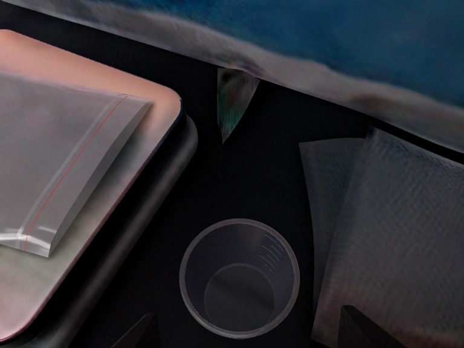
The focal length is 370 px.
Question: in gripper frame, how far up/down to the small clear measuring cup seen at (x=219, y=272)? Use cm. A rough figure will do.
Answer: 2 cm down

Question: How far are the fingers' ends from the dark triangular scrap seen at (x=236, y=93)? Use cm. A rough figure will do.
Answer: 13 cm

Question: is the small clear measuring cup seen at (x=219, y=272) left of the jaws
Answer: yes

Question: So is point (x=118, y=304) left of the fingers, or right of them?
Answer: left

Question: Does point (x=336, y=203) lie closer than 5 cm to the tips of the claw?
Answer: no

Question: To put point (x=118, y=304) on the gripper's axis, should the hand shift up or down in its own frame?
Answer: down

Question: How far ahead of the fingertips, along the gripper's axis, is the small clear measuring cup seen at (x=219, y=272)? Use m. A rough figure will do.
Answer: 0.05 m

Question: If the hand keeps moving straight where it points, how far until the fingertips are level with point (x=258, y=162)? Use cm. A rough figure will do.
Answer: 10 cm

